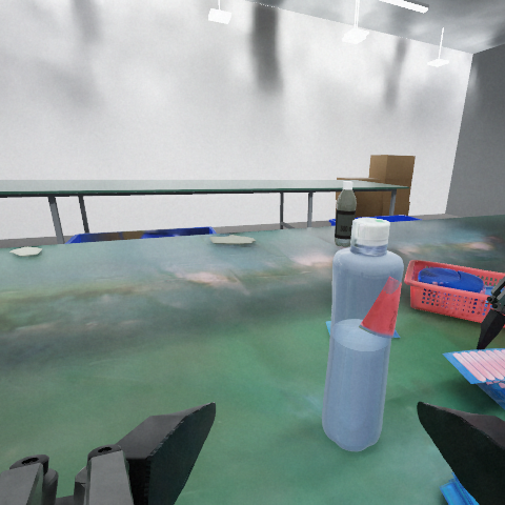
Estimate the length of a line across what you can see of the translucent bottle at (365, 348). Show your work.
Actual size ≈ 5.6 cm
Edges: (329, 346), (390, 350)
Apparent size = √((390 − 329)² + (350 − 346)²) = 61 px
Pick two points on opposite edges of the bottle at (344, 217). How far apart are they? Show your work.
Actual size ≈ 19.5 cm
Edges: (342, 246), (347, 187)
Apparent size = √((347 − 342)² + (246 − 187)²) = 59 px
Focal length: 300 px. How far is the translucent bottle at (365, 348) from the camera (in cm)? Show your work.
Distance from the camera = focal length × actual size ÷ apparent size = 300 × 5.6 ÷ 61 = 27.5 cm
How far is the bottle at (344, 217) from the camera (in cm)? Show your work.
Distance from the camera = focal length × actual size ÷ apparent size = 300 × 19.5 ÷ 59 = 99.2 cm
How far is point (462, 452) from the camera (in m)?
0.094
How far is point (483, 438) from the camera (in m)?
0.084
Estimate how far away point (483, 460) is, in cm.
8.4
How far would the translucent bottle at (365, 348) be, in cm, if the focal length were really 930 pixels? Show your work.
Distance from the camera = focal length × actual size ÷ apparent size = 930 × 5.6 ÷ 61 = 85.4 cm
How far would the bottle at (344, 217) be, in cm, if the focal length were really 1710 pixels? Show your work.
Distance from the camera = focal length × actual size ÷ apparent size = 1710 × 19.5 ÷ 59 = 565.2 cm
